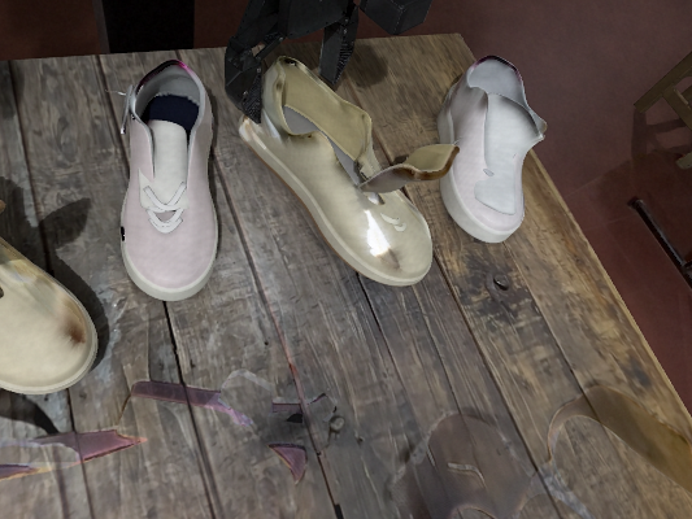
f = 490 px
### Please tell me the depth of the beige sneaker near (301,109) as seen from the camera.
That's 59.9 centimetres.

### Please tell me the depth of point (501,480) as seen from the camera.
That's 49.4 centimetres.

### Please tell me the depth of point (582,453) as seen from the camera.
That's 53.3 centimetres.

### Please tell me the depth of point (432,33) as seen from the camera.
That's 225.8 centimetres.

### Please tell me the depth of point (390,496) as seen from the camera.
That's 45.7 centimetres.

